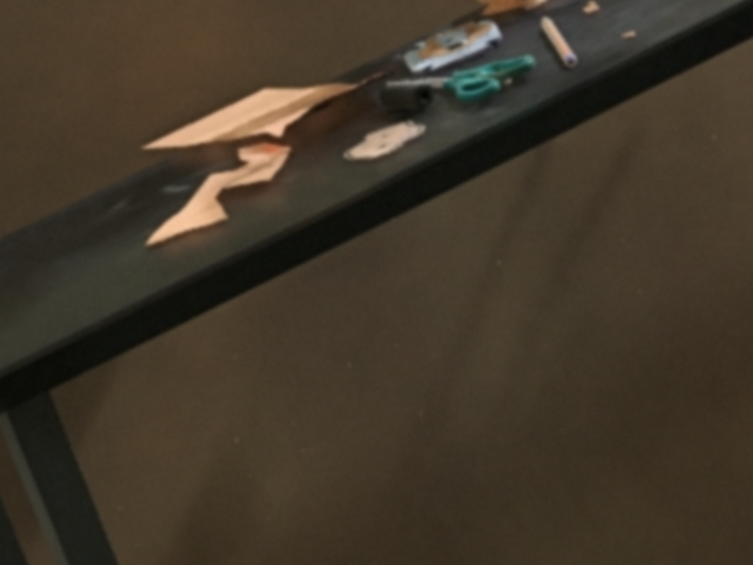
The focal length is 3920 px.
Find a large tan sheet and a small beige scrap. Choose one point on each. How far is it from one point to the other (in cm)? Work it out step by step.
Large tan sheet: pixel (267, 105), depth ≈ 315.1 cm
Small beige scrap: pixel (400, 134), depth ≈ 292.4 cm
Difference across the image ≈ 10.6 cm
Depth difference = 315.1 − 292.4 = 22.7 cm
Distance = √(difference across the image² + depth difference²) = √(10.6² + 22.7²) = 25.1 cm
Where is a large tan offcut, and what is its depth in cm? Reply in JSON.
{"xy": [198, 208], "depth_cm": 292.3}
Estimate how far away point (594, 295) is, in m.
3.394
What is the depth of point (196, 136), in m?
3.138
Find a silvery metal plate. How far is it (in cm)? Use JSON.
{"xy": [413, 61], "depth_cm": 310.8}
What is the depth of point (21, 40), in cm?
315.3
